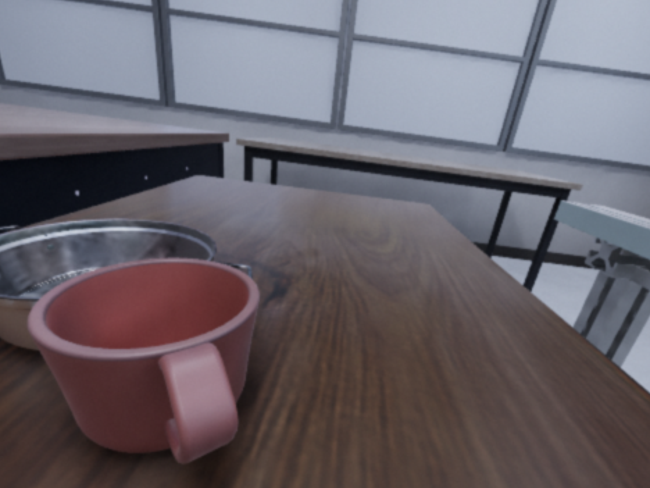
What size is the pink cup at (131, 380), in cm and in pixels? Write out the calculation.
True size ≈ 6.3 cm
Edges: (119, 451), (152, 258)
Apparent size = √((152 − 119)² + (451 − 258)²) = 196 px
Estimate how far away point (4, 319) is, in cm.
11.7
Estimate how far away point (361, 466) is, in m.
0.101
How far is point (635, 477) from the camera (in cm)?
11.0
